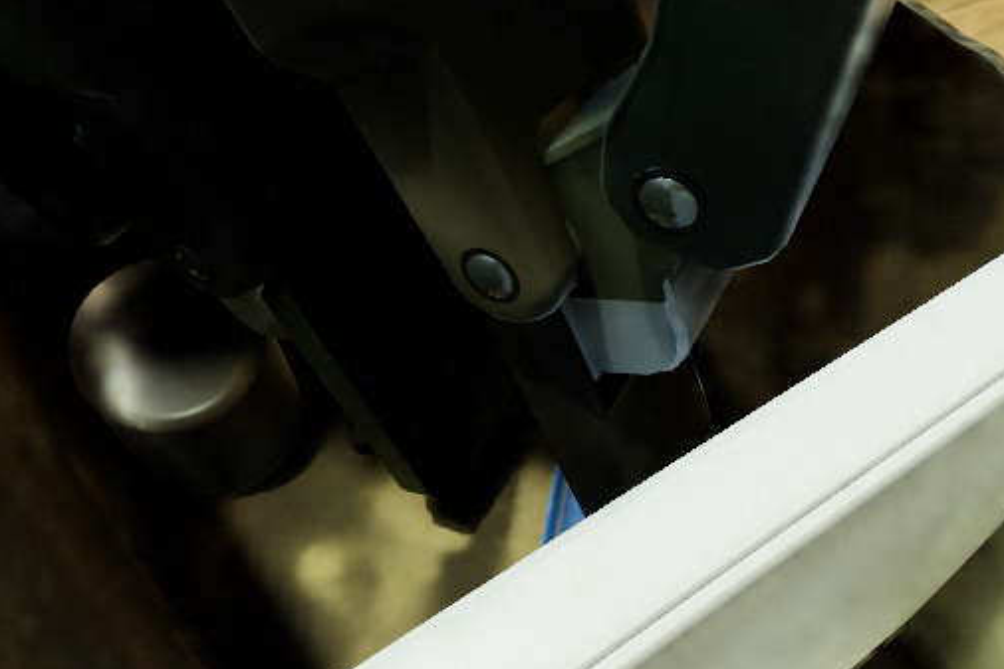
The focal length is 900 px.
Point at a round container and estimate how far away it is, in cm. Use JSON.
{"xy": [179, 336], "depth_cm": 12.5}
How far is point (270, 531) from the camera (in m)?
0.132
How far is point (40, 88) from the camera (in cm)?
10.6
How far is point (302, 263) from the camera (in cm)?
9.8
